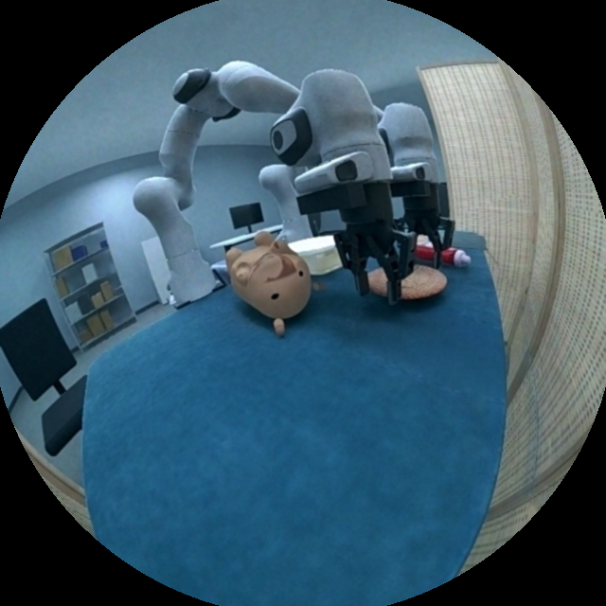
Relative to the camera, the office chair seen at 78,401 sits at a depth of 54.4 centimetres.
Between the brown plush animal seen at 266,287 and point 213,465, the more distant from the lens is the brown plush animal seen at 266,287.
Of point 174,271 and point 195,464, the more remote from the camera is point 174,271.
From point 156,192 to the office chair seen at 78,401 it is 102.4 centimetres.
